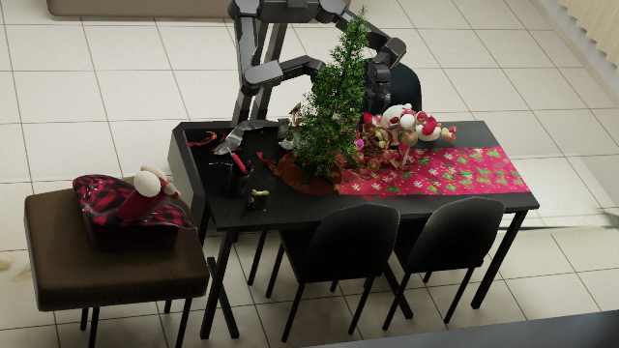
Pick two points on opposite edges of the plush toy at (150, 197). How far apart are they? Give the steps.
Real size ≈ 20.1 cm
Endpoints: (141, 218), (163, 173)
Apparent size = √((163 - 141)² + (218 - 173)²) = 50 px
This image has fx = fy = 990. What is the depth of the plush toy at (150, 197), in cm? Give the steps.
Depth = focal length · real size / apparent size = 990 · 20.1 / 50 = 398.0 cm
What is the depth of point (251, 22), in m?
4.286
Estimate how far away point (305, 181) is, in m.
4.294
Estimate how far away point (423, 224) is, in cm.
473.6
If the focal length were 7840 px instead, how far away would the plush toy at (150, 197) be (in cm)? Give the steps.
Depth = focal length · real size / apparent size = 7840 · 20.1 / 50 = 3151.7 cm
